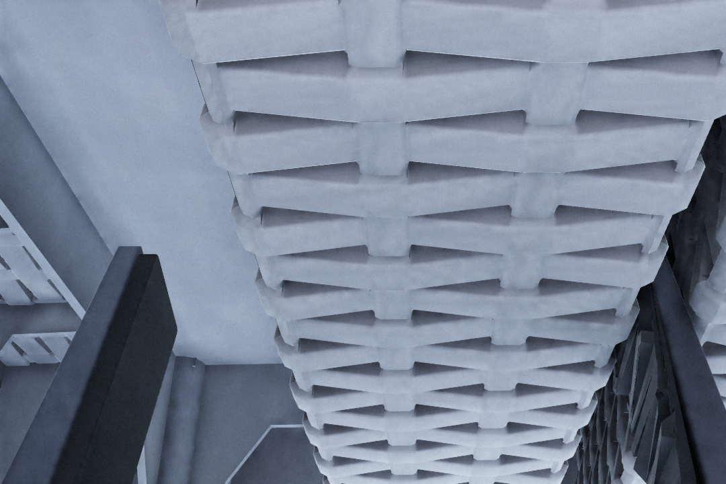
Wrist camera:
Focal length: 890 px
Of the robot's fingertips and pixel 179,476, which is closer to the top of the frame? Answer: the robot's fingertips
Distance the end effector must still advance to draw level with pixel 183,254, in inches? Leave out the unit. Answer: 2.9
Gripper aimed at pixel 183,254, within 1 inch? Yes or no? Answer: no
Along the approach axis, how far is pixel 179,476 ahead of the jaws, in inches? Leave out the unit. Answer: 2.2
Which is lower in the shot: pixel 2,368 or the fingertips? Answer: pixel 2,368
